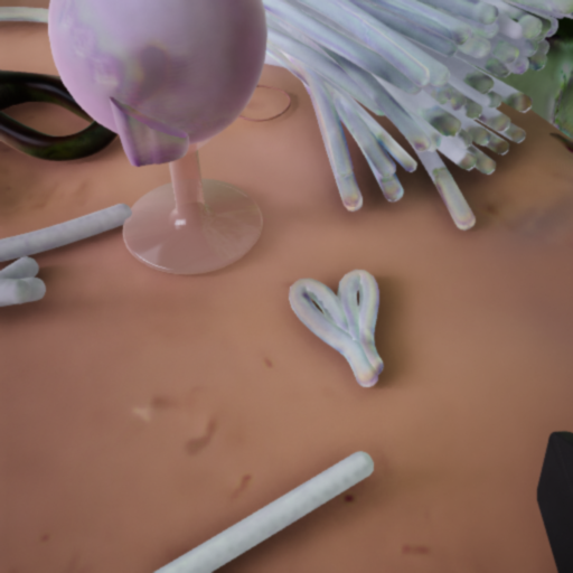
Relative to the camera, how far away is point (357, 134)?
23.1cm

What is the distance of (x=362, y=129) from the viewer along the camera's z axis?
231 mm

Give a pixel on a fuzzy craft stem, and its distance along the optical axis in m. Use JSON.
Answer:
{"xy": [21, 243], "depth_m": 0.206}

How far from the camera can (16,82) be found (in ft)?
0.880

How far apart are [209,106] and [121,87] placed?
0.023 m

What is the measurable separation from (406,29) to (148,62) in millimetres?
111

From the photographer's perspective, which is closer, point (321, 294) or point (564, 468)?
point (564, 468)

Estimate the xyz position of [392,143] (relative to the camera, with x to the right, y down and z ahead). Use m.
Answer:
(0.041, -0.055, 0.234)

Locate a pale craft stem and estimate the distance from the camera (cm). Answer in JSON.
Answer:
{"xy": [439, 69], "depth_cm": 20.3}

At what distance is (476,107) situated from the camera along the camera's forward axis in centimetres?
22.5

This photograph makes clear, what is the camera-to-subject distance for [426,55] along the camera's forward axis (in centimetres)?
20.8

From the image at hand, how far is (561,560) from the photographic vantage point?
0.301 feet

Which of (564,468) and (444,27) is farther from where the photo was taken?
(444,27)

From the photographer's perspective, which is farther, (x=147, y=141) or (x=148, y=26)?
(x=147, y=141)

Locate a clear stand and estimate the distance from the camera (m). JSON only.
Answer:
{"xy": [168, 233], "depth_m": 0.212}

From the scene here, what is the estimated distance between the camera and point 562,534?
91 mm

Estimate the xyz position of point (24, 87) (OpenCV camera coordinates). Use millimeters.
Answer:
(-117, -89, 270)

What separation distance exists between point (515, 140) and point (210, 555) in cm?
19.8

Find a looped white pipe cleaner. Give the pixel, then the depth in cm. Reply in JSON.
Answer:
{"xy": [354, 335], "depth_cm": 17.9}

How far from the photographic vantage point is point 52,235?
0.684ft
